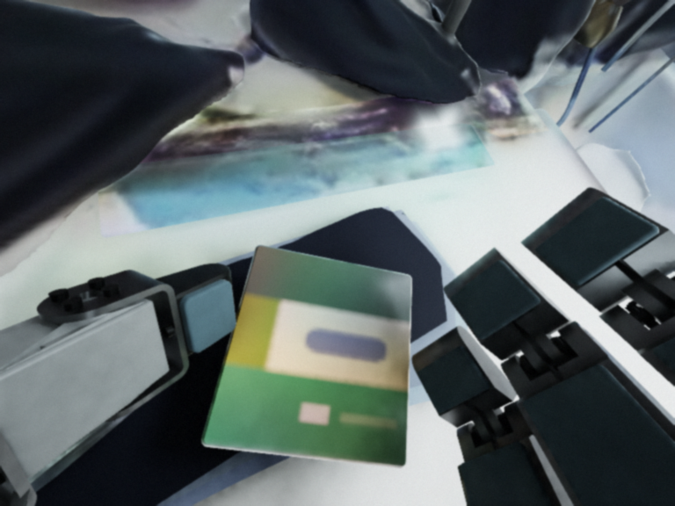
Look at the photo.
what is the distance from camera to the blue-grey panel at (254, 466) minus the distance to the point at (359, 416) 0.023 m
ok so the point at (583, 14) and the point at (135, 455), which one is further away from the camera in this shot the point at (583, 14)
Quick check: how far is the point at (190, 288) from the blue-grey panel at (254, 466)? 0.098 m
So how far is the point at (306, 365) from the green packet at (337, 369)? 0.013 m
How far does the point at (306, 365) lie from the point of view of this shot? 0.112 m
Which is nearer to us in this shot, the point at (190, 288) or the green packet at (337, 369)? the point at (190, 288)
